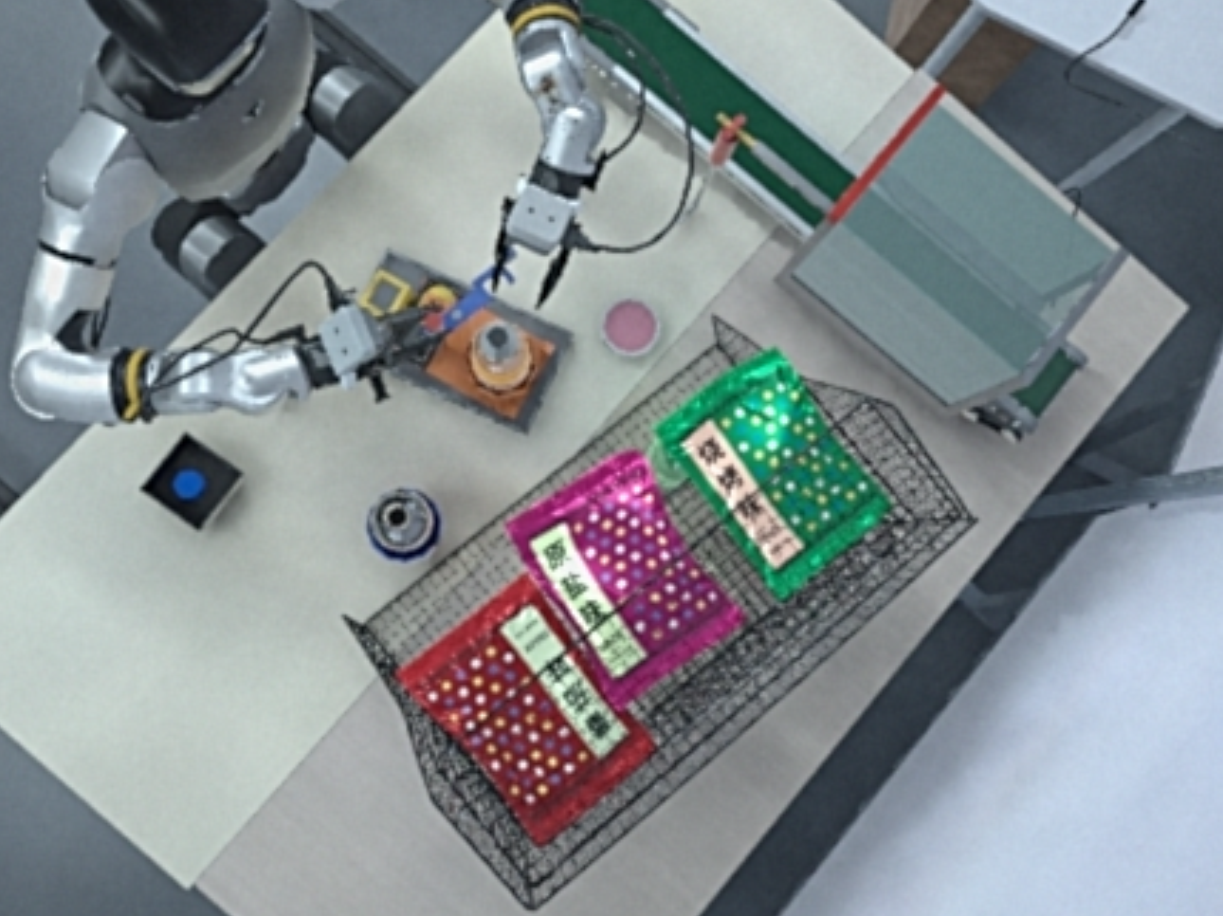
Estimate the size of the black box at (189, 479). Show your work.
True span ≈ 8.2 cm
Opposite edges: (162, 459), (224, 505)
Span in pixels = √((224 − 162)² + (505 − 459)²) = 77 px
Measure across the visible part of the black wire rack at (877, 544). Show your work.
True span ≈ 52.4 cm
Opposite edges: (421, 779), (872, 396)
Span in pixels = √((872 − 421)² + (779 − 396)²) = 592 px
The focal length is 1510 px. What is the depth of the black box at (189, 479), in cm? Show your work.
Depth = focal length × true span ÷ span in pixels = 1510 × 8.2 ÷ 77 = 160.8 cm
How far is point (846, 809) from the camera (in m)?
2.43
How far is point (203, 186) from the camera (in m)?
1.48
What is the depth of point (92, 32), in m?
2.43
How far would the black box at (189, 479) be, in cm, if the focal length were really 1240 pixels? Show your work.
Depth = focal length × true span ÷ span in pixels = 1240 × 8.2 ÷ 77 = 132.1 cm
